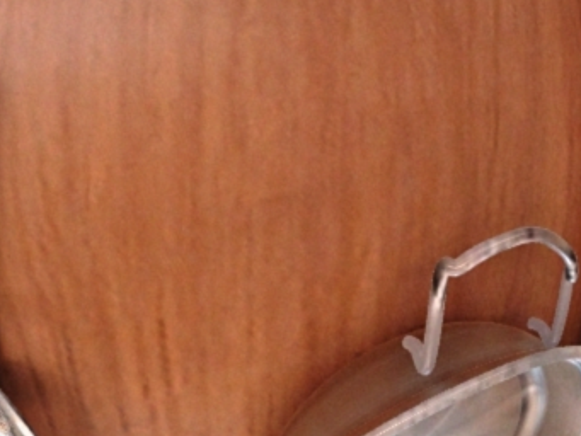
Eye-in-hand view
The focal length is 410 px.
[request] How far from the camera would you say the point at (79, 343) is, in cm? Return JSON.
[reply] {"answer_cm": 7.7}
[request] How far apart, point to point, are the silver metal container at (438, 404) and the point at (486, 50), in cm? Return JSON.
[reply] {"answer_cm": 7.7}
[request] Which has the larger distance to the camera, the silver metal container at (438, 404) or the point at (486, 50)? Return JSON.
[reply] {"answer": "point at (486, 50)"}
[request] Estimate depth: the point at (142, 40). (in cm) Return JSON.
[reply] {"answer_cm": 7.0}
[request] I want to know how far the point at (275, 280) is from the camera. (in cm) Return JSON.
[reply] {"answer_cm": 8.3}
[request] how far away is the point at (97, 40) from the camera in this shot
(in cm) Return JSON.
[reply] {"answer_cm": 6.8}
[request] Determine whether the point at (86, 191) is located at a distance greater than 20 cm from the camera. Return JSON.
[reply] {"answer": false}
